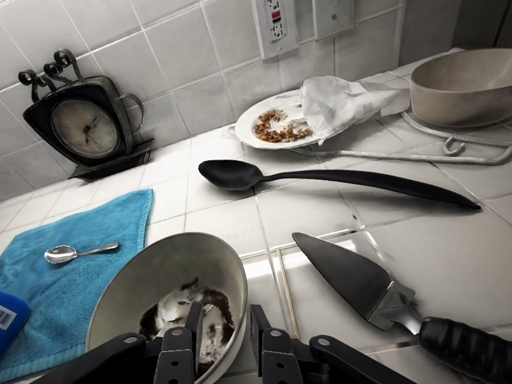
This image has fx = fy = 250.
The thin wooden chopstick lies ahead of the gripper tips, along the gripper axis, by 6.7 cm.
With the gripper as reference, the white paper napkin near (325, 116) sits to the right.
To bring the tool in line with the thin wooden chopstick, nudge it right.
Right now, the black serving spoon near (223, 178) is 27.8 cm from the gripper tips.
The up/down move of the end effector in its own frame that lines it up with the surface at (418, 239) is 4.0 cm up.
